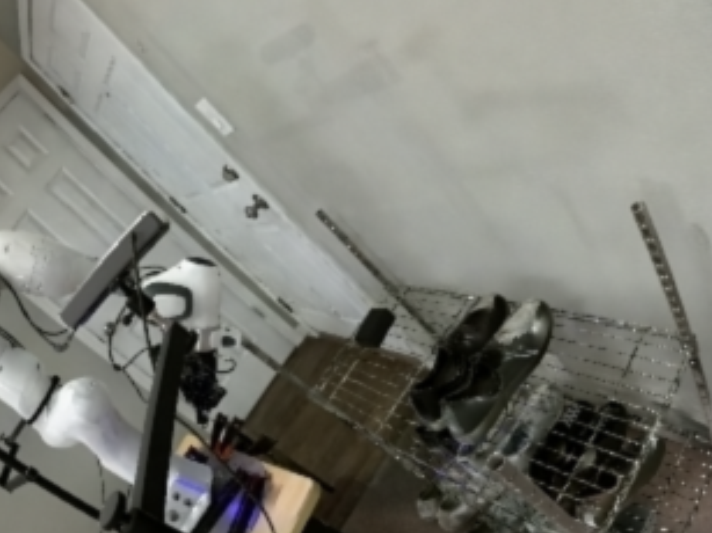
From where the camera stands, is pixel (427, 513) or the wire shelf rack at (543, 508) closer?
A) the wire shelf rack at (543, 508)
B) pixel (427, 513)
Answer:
A) the wire shelf rack at (543, 508)
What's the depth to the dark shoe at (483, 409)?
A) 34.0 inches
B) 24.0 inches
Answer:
A) 34.0 inches
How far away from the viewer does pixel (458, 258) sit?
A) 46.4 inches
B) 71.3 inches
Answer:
A) 46.4 inches
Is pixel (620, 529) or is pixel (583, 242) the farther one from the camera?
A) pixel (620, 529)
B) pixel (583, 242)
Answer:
A) pixel (620, 529)
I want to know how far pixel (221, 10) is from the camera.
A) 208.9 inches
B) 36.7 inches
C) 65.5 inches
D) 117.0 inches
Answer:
B) 36.7 inches
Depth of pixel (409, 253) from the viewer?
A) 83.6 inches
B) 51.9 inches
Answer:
B) 51.9 inches
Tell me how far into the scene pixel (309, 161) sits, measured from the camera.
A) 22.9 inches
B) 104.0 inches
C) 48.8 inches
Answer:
C) 48.8 inches
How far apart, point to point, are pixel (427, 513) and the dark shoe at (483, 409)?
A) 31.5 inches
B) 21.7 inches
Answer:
A) 31.5 inches
